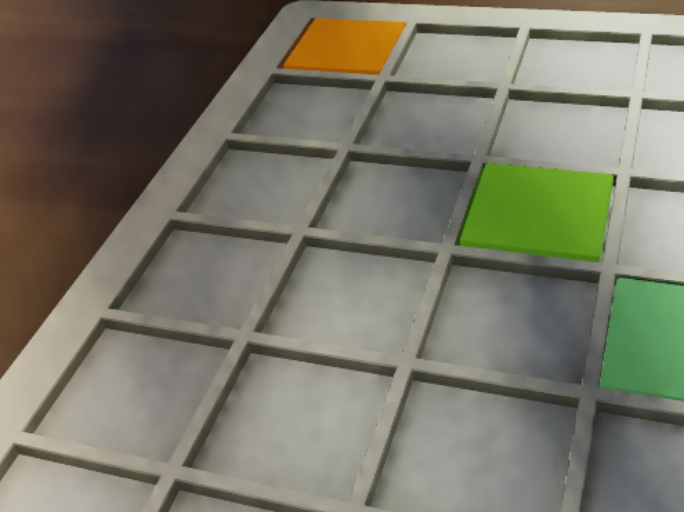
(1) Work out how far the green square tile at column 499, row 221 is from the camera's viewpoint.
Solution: 0.180 m
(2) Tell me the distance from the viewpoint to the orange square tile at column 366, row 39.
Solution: 0.242 m
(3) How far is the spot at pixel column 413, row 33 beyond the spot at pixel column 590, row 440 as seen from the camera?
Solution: 0.105 m
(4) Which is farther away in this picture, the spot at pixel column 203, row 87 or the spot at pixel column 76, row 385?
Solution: the spot at pixel column 203, row 87
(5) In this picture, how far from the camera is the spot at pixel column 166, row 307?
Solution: 0.177 m
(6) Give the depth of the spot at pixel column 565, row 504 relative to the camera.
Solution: 0.132 m
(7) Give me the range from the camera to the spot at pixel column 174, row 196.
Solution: 0.199 m
